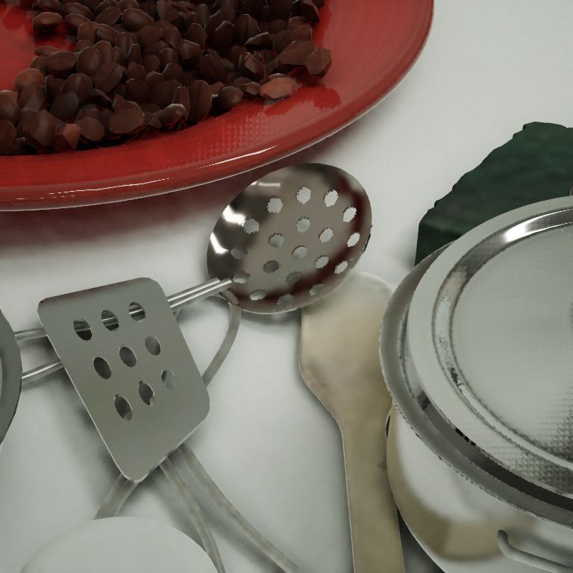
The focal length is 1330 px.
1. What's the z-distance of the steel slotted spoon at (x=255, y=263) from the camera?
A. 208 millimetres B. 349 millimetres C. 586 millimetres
B
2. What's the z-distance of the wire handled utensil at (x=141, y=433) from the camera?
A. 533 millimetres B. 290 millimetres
B
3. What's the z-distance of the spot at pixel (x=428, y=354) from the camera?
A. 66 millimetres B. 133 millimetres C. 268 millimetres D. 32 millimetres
C
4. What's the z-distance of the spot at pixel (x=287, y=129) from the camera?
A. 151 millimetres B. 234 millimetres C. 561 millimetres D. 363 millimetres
D
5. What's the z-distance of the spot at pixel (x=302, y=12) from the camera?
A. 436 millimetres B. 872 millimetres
A
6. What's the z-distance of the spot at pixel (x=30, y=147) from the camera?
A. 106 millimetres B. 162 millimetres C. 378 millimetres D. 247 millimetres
C
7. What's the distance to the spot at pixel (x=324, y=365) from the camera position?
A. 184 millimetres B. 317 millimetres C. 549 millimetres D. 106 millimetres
B
